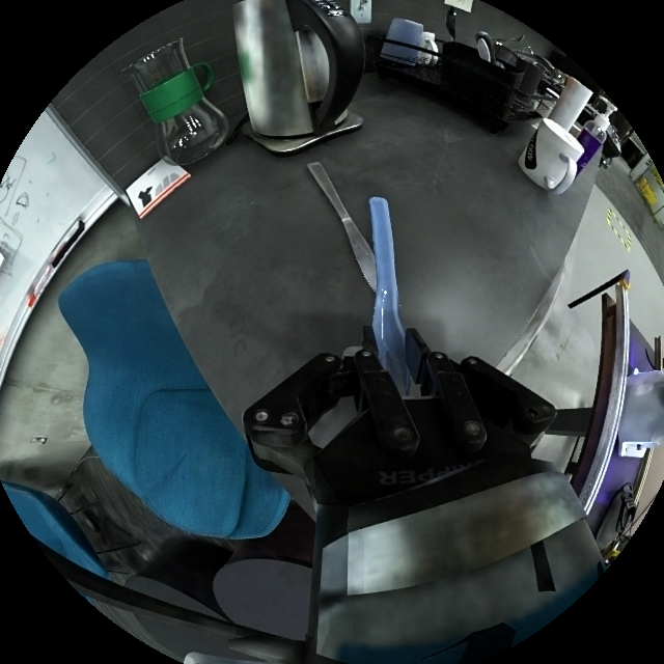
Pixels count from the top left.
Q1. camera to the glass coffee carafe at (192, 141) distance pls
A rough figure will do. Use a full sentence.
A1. The glass coffee carafe at (192, 141) sits 26 cm from the camera.

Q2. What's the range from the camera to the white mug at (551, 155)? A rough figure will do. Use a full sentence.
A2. The white mug at (551, 155) lies at roughly 21 cm from the camera.

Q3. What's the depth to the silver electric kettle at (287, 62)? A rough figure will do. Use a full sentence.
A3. The distance between the lens and the silver electric kettle at (287, 62) is 16 cm.

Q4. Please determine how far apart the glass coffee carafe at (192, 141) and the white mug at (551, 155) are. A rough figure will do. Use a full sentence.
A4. The distance separating the glass coffee carafe at (192, 141) and the white mug at (551, 155) is roughly 55 cm.

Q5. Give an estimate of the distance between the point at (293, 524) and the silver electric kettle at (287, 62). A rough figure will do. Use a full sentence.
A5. From the point at (293, 524) to the silver electric kettle at (287, 62) it is 121 cm.

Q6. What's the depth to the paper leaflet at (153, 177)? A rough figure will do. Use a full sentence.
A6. The paper leaflet at (153, 177) has a depth from the camera of 30 cm.

